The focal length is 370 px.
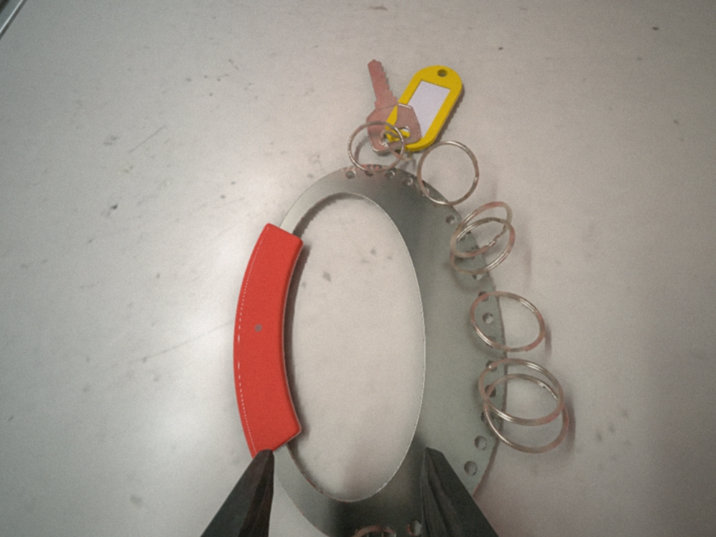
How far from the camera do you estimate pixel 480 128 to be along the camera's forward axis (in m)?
0.158

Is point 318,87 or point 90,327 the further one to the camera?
point 318,87

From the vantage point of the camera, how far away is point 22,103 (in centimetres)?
18.9

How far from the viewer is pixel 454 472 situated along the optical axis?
8.1 cm

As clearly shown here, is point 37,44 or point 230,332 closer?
point 230,332

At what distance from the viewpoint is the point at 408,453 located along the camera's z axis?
11.6cm

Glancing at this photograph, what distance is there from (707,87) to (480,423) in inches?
6.70

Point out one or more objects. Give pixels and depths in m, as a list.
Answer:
- key [421, 105]: 0.162 m

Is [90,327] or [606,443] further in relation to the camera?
[90,327]

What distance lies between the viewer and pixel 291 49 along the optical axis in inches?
7.26

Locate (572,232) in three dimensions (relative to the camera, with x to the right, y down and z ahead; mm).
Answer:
(81, -14, 139)

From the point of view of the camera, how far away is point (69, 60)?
7.73 inches

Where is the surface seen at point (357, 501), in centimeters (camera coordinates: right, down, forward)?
(0.0, 7.1, 11.2)

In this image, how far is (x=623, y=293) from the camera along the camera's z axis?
0.130 m

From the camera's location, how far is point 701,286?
128mm

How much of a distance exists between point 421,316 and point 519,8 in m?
0.162

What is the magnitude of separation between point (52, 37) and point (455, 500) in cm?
28.9

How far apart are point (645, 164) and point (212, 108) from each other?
0.622 feet
